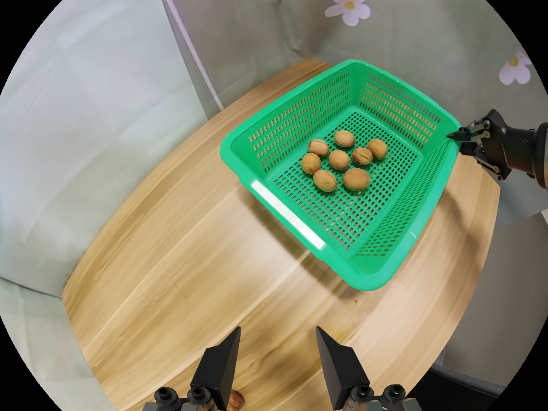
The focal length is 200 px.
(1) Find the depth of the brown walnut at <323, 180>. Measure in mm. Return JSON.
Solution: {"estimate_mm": 294}
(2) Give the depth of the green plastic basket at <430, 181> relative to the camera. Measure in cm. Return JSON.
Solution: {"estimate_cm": 21.5}
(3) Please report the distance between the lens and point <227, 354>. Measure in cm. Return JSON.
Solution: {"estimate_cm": 7.8}
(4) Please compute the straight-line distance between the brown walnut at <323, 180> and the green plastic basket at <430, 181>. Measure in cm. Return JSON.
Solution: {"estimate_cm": 15.7}
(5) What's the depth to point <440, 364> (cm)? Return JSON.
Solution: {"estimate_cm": 49.4}
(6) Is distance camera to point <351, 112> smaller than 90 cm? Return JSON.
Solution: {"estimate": true}
